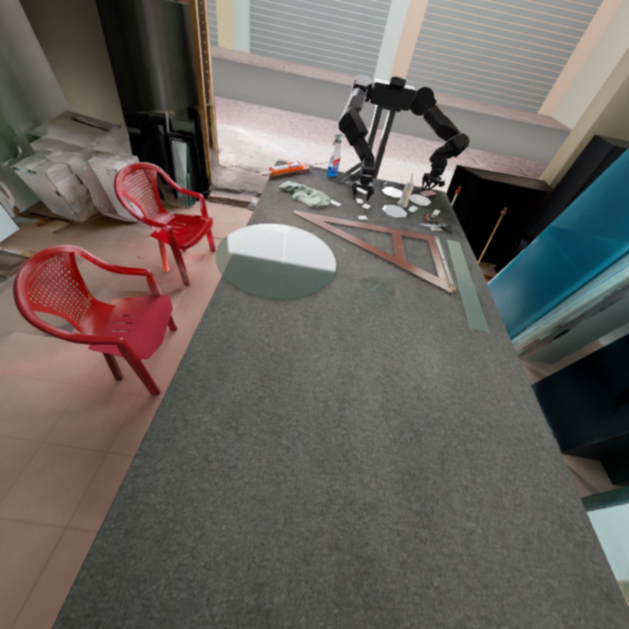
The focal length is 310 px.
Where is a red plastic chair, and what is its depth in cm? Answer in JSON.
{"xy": [205, 224], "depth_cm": 227.6}
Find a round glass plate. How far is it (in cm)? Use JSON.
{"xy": [305, 269], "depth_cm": 137.2}
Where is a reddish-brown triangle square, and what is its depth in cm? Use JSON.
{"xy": [434, 246], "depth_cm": 166.7}
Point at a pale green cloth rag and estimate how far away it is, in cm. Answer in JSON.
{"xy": [311, 194], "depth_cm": 185.7}
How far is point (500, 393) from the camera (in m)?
1.081
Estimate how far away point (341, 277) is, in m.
1.386
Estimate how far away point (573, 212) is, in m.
2.086
